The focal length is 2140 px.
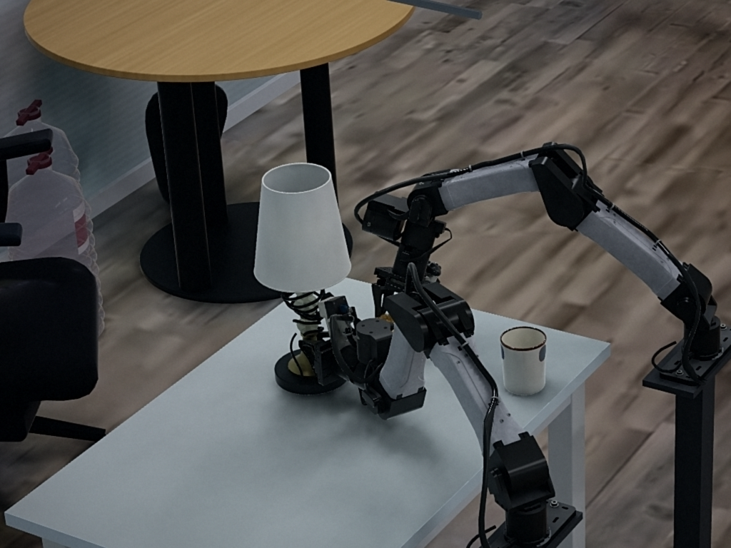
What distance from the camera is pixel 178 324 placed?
551.2 centimetres

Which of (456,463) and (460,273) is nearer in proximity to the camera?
(456,463)

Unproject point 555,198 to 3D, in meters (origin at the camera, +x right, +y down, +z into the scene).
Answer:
(0.318, -0.126, 3.574)

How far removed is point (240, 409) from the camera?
11.906 feet

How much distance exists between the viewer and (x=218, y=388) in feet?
12.120

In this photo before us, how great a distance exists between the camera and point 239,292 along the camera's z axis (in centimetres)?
561.1

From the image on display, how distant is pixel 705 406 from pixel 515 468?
65.6cm

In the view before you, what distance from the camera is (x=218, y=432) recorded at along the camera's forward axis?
356.8 centimetres

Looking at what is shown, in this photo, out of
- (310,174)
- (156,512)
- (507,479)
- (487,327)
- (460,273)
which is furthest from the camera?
(460,273)

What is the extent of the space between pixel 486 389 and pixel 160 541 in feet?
1.824

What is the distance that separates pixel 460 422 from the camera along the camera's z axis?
355.2cm

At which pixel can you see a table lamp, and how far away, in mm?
(287, 233), 3509 mm

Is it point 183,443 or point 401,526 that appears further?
point 183,443

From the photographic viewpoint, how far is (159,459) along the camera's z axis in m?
3.502

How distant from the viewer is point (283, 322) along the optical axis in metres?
3.891

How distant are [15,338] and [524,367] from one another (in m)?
1.468

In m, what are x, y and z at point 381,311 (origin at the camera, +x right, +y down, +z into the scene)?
(0.028, 0.066, 3.778)

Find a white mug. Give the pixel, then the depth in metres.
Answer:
[526, 367], 3.584 metres

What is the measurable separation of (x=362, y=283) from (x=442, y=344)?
30.62 inches
